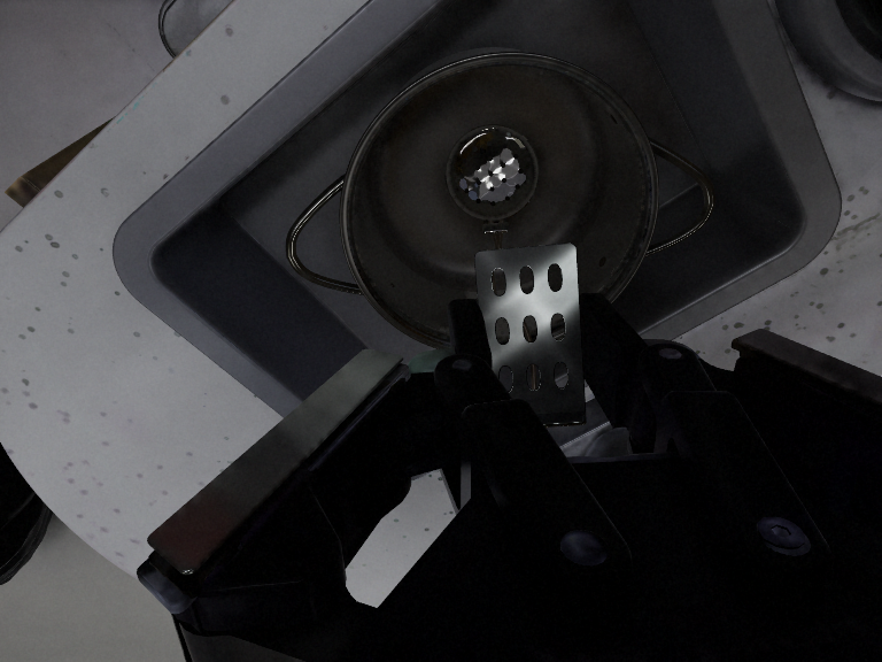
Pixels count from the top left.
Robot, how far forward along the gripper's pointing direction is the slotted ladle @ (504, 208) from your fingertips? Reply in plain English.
Along the tool axis, the slotted ladle @ (504, 208) sits beyond the tool tip by 12.8 cm.

